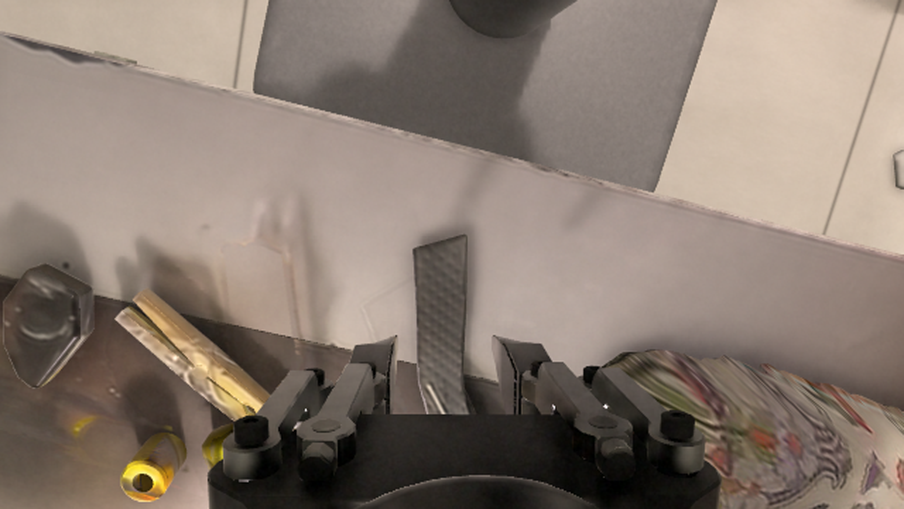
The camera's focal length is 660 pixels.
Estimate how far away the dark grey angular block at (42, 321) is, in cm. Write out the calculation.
Physical span ≈ 3.7 cm
Opposite edges: (11, 361), (77, 278)
Span in pixels = √((77 − 11)² + (361 − 278)²) = 106 px
Distance from the camera = focal length × physical span / span in pixels = 660 × 3.7 / 106 = 23.0 cm
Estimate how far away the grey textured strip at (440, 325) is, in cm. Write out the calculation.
Physical span ≈ 1.9 cm
Opposite edges: (416, 326), (466, 324)
Span in pixels = √((466 − 416)² + (326 − 324)²) = 50 px
Distance from the camera = focal length × physical span / span in pixels = 660 × 1.9 / 50 = 25.1 cm
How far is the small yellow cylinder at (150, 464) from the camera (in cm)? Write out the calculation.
Physical span ≈ 1.6 cm
Opposite edges: (135, 455), (172, 479)
Span in pixels = √((172 − 135)² + (479 − 455)²) = 44 px
Distance from the camera = focal length × physical span / span in pixels = 660 × 1.6 / 44 = 24.0 cm
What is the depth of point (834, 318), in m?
0.266
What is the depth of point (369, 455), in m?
0.124
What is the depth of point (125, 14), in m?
0.928
